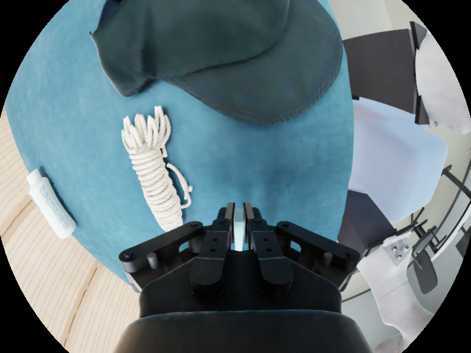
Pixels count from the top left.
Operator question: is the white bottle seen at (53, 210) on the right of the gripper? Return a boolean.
false

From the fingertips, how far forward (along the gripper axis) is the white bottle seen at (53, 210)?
around 4.3 cm

